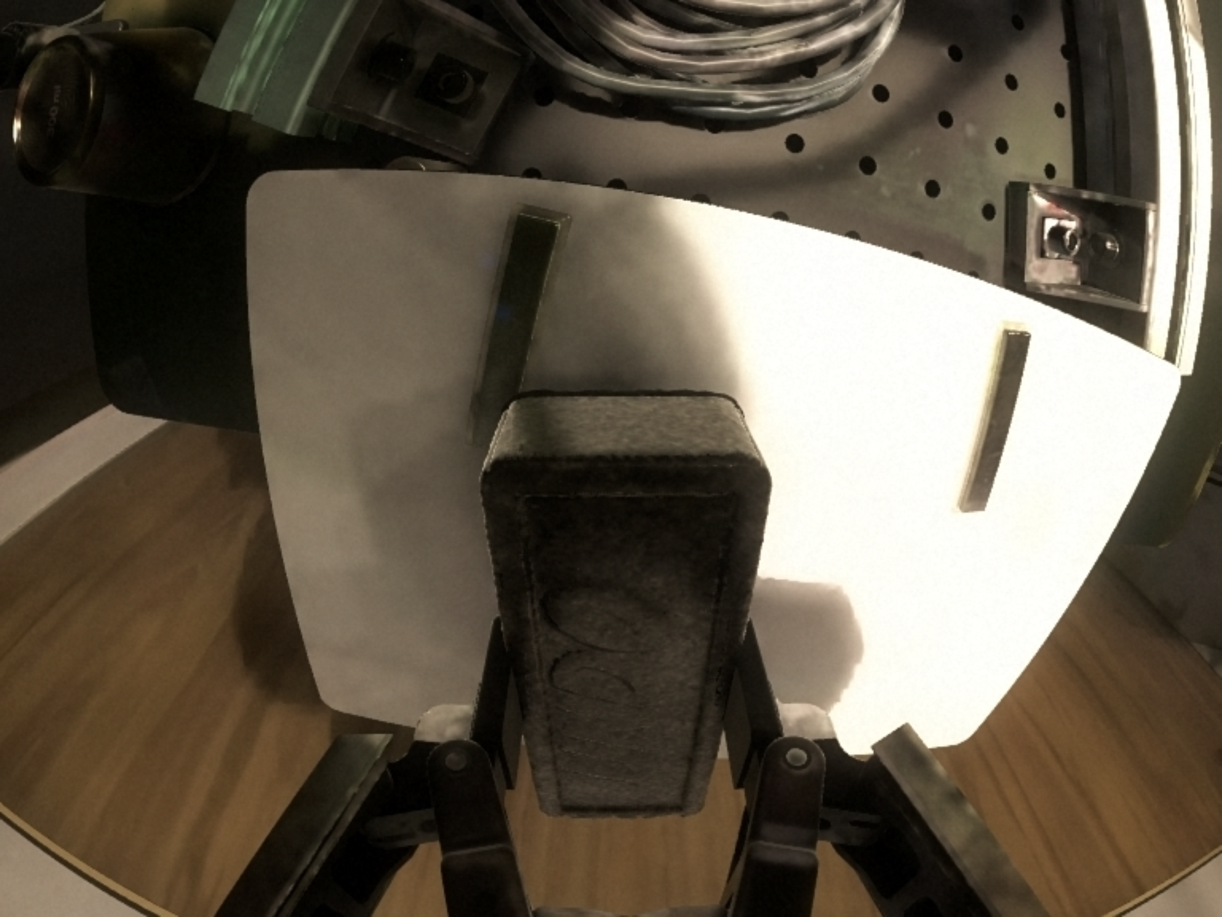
### What's the grasp width for the dark grey block at pixel [613, 553]?
4.9cm

### Compute the depth of the dark cup at pixel [86, 102] in camera coordinates.
8.8cm

### the grey cable coil at pixel [692, 101] or the dark grey block at pixel [613, 553] nearer to camera
The dark grey block

